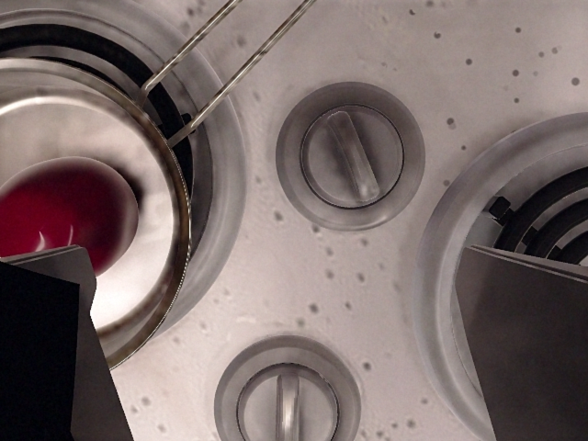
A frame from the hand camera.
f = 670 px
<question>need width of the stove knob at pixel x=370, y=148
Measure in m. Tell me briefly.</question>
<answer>I'd put it at 0.035 m.</answer>
